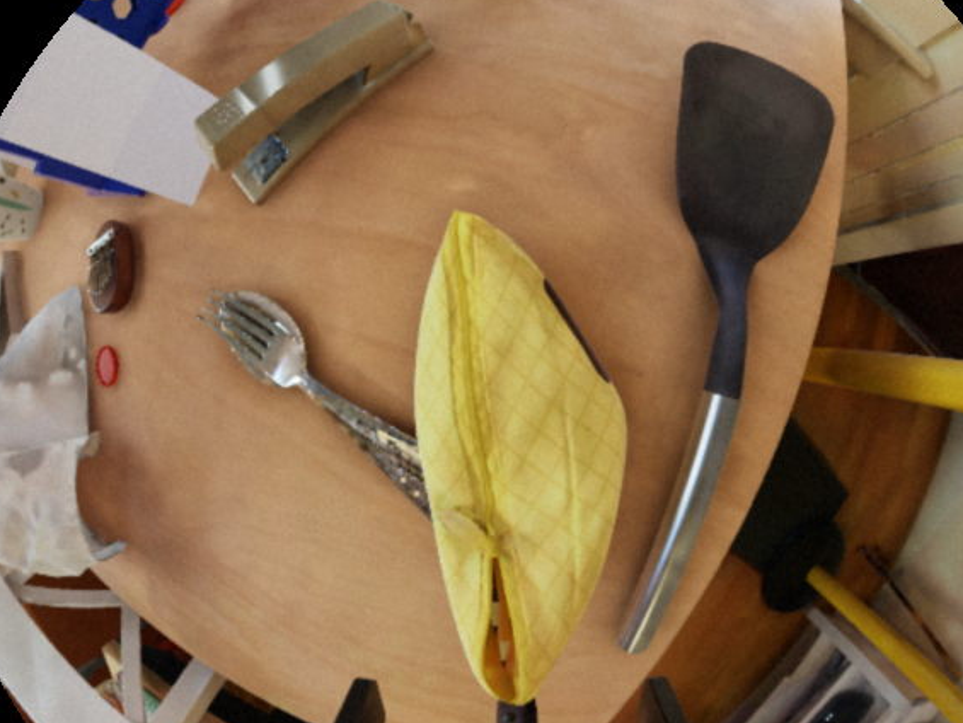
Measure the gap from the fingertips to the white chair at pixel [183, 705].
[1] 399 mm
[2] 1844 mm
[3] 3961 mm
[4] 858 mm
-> [1] 399 mm
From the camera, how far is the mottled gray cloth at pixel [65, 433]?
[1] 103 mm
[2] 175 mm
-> [2] 175 mm
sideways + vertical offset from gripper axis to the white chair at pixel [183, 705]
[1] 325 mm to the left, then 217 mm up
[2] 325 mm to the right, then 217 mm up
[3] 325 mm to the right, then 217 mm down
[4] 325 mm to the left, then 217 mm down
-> [4] 325 mm to the left, then 217 mm down
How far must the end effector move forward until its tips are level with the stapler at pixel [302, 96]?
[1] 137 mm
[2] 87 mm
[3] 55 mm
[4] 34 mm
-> [3] 55 mm
